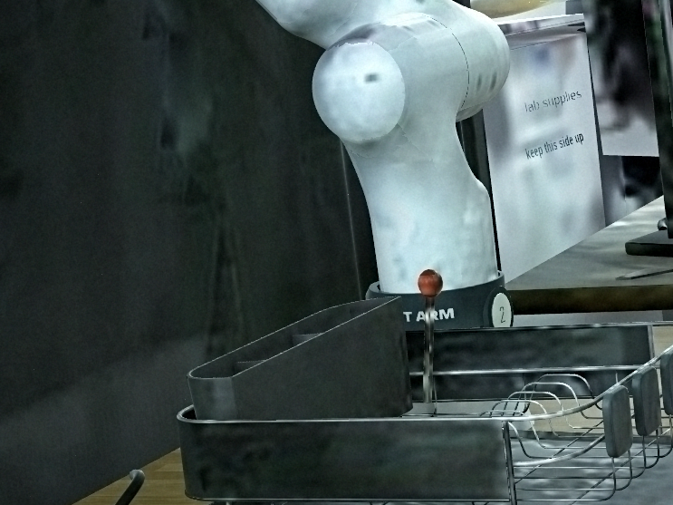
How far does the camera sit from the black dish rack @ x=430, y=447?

roughly 2.07 m

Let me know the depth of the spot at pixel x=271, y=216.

roughly 2.93 m

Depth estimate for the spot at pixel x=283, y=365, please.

roughly 2.22 m

